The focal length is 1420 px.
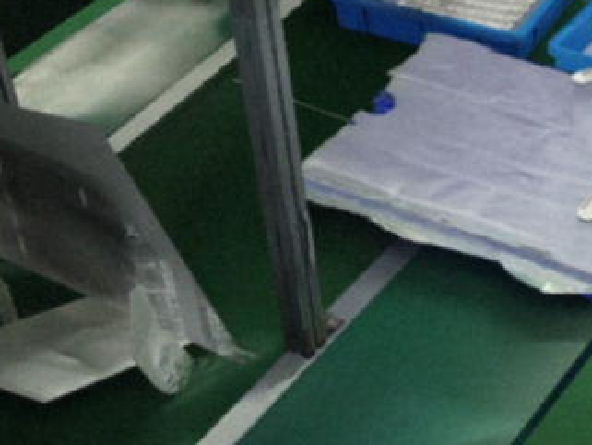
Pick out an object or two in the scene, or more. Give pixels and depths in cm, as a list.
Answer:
- pale sheet [522, 263]: 184.0 cm

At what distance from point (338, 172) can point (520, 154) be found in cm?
25.8

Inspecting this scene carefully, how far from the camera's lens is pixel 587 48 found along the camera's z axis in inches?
90.35

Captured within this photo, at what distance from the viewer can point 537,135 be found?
2.007m

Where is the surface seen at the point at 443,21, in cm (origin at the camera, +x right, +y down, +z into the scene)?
(23.8, -32.5, 228.6)

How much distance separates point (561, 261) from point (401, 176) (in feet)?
0.909

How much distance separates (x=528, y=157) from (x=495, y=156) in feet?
0.153

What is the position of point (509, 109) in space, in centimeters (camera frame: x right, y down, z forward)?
(31.2, -16.4, 205.8)

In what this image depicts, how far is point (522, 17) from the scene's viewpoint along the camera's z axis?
7.840ft

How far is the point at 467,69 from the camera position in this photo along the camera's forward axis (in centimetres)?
214.0

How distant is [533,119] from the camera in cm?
203.6

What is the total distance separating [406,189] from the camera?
6.408 feet

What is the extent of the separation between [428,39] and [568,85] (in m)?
0.245

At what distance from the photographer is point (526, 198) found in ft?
6.271

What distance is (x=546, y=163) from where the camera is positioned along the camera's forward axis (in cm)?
196.2
